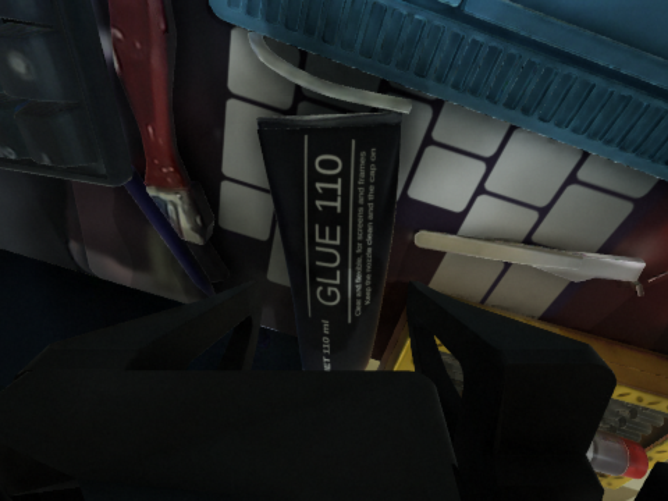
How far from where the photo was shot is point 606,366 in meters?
0.060

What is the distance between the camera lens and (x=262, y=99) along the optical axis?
0.150m

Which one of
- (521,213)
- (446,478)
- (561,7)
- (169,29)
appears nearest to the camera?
(446,478)

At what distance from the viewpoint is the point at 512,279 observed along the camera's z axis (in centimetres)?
17.8

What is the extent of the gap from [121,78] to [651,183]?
20.9 centimetres

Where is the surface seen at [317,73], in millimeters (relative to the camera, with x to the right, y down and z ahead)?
(-6, -67, 140)

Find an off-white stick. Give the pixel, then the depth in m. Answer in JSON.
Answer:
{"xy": [537, 258], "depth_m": 0.161}

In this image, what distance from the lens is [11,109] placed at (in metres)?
0.136

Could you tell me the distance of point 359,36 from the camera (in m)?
0.125

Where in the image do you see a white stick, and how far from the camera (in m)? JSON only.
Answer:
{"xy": [600, 265], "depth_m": 0.159}

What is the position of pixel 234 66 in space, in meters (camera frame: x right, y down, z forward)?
(-0.038, -0.071, 0.144)

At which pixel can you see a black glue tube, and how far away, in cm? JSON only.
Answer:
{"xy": [334, 313], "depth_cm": 16.4}

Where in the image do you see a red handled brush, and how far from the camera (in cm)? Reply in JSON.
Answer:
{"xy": [183, 201], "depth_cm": 17.0}

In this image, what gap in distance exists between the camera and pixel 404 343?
0.168m

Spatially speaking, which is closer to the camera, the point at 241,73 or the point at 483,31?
the point at 483,31

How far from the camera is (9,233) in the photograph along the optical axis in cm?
22.6

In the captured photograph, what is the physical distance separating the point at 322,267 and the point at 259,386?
0.099 metres

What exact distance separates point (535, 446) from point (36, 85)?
17.2 cm

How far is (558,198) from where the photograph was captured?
151 millimetres

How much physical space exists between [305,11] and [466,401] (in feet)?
0.414

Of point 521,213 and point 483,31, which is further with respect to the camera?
point 521,213
